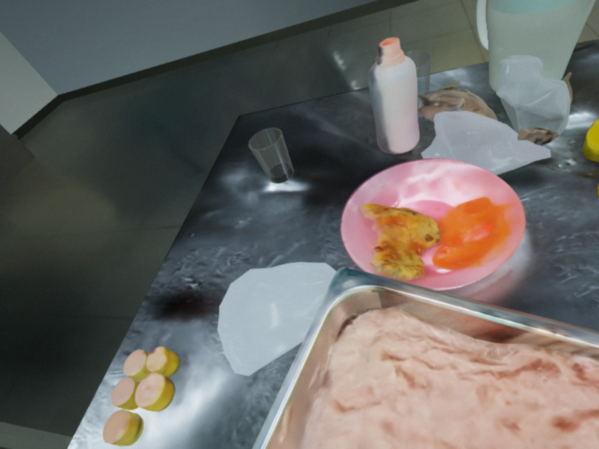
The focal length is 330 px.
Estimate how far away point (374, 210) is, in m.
0.462
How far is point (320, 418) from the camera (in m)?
0.323
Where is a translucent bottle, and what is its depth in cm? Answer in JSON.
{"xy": [399, 82], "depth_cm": 48.7}
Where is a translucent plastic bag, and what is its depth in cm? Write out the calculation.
Position in the image: (476, 143)
Opposite edges: (436, 132), (548, 158)
Apparent span = sqrt((548 - 436)^2 + (158 - 132)^2) = 115 px
Physical span ≈ 16.3 cm
Distance from the camera = focal length * physical span / apparent span = 330 * 16.3 / 115 = 46.8 cm
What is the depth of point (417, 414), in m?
0.298
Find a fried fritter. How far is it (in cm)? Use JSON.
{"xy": [418, 229], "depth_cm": 43.7}
